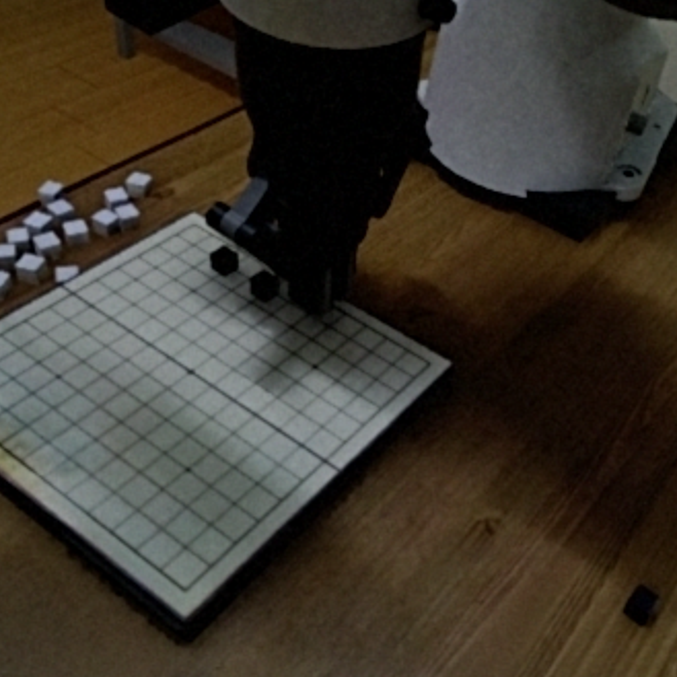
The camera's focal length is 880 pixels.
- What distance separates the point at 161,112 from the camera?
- Approximately 2.083 m
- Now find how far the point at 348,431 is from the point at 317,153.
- Approximately 0.130 m
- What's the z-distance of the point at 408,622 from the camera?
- Approximately 0.365 m
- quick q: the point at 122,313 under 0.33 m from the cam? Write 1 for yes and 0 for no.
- 0
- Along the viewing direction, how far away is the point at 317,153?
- Approximately 0.371 m
